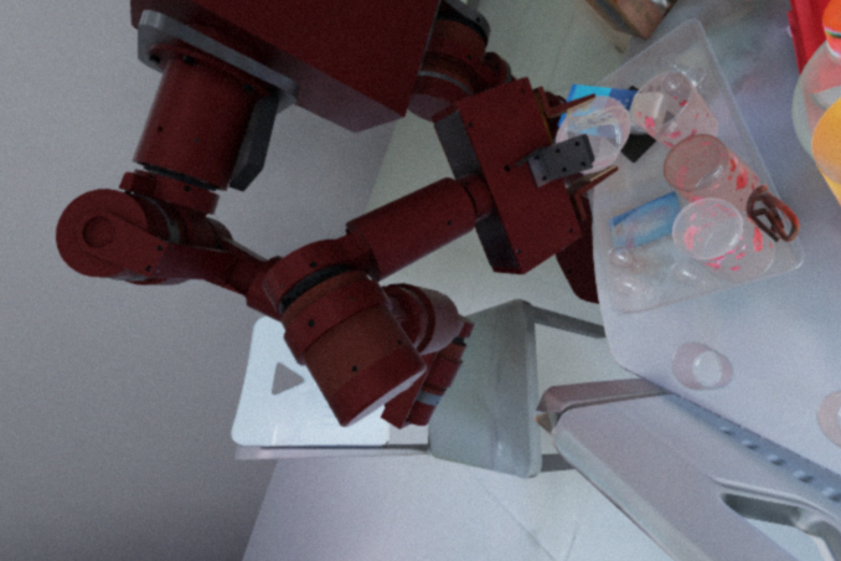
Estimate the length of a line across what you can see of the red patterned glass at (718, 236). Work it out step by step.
Physical size ≈ 10.7 cm
Opposite edges: (682, 208), (763, 272)
Size in pixels = √((763 - 682)² + (272 - 208)²) = 103 px
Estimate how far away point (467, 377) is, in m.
1.183
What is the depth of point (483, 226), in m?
0.349
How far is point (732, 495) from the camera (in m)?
0.317
